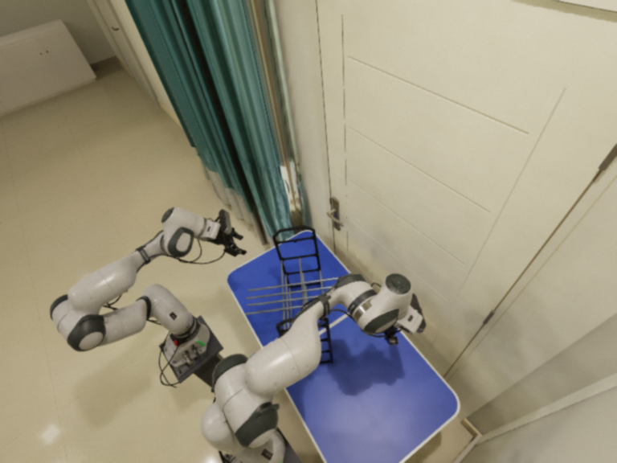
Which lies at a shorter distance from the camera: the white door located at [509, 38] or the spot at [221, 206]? the white door located at [509, 38]
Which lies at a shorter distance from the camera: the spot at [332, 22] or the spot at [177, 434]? the spot at [332, 22]
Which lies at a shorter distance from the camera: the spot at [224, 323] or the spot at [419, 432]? the spot at [419, 432]
